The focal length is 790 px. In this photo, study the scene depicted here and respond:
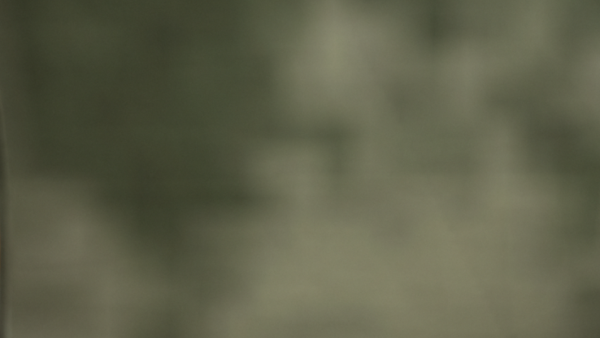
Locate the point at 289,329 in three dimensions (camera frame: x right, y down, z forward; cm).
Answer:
(-0.1, 1.6, 8.1)

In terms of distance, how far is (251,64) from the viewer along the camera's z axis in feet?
0.25

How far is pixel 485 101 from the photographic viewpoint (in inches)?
3.01

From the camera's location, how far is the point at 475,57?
0.248ft

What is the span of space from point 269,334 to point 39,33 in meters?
0.04

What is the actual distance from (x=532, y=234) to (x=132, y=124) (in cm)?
4.1

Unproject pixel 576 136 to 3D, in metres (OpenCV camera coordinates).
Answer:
(0.027, -0.003, 0.077)

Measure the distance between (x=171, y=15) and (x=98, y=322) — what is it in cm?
3.2

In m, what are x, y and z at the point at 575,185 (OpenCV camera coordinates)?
(0.027, 0.002, 0.078)

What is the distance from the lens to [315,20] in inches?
2.96

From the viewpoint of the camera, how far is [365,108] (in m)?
0.08

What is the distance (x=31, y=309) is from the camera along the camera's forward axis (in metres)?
0.08

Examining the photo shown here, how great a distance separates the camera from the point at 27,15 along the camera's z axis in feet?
0.25

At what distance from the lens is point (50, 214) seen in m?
0.08

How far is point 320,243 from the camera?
0.259 feet
